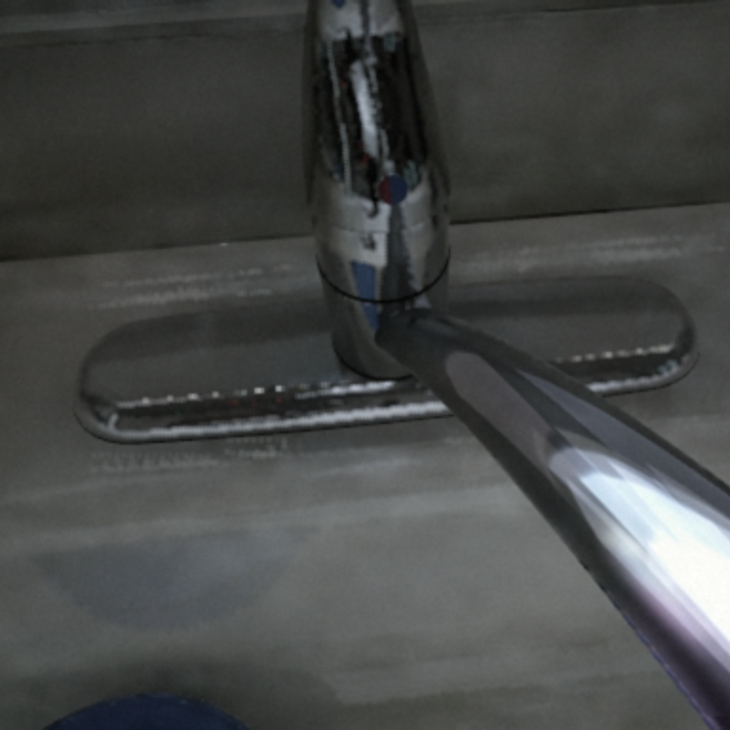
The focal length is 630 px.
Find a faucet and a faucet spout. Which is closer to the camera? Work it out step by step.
Faucet: pixel (384, 94), depth ≈ 15.8 cm
Faucet spout: pixel (725, 576), depth ≈ 7.9 cm
Depths: 7.9 < 15.8
Closer: faucet spout
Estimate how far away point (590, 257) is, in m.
0.293
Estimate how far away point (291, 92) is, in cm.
28.1
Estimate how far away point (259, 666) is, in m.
0.343
